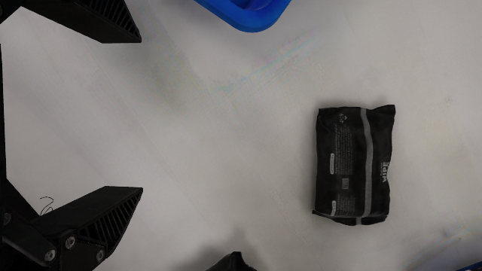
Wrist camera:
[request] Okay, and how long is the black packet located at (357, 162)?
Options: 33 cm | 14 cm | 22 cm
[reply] 14 cm
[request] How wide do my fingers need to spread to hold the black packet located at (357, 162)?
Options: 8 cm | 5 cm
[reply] 8 cm
